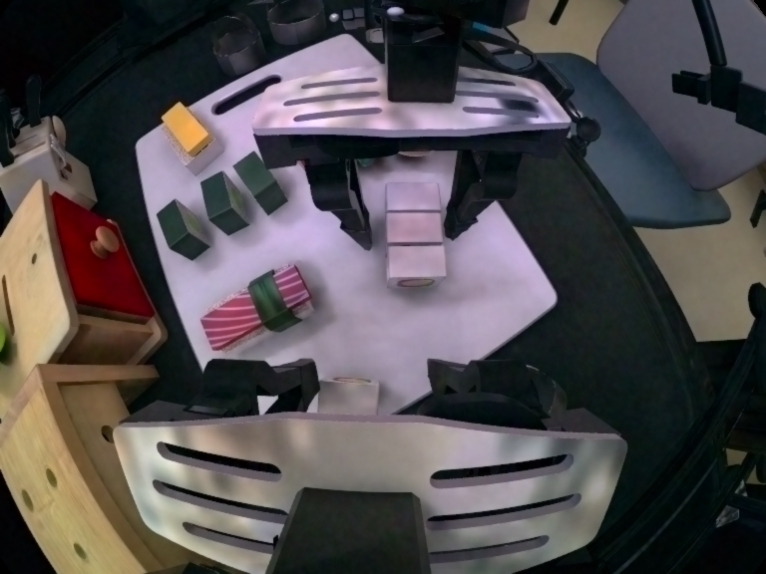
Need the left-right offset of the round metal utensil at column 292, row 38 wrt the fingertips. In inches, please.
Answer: left 3.9 inches
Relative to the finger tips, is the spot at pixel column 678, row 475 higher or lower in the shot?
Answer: lower
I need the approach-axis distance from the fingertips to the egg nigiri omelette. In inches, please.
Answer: ~1.8 inches
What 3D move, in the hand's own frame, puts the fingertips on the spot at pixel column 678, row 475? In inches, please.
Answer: right 12.3 inches; down 5.8 inches; forward 0.3 inches
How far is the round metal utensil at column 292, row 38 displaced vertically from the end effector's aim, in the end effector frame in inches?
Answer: up 13.2 inches
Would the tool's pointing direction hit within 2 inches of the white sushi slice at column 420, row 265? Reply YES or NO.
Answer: NO
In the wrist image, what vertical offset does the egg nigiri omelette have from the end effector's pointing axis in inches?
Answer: up 7.0 inches
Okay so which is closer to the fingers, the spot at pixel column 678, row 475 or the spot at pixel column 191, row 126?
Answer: the spot at pixel column 191, row 126
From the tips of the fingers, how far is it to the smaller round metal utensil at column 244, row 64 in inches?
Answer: ~13.5 inches
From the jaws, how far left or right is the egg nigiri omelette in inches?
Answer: left 6.0 inches
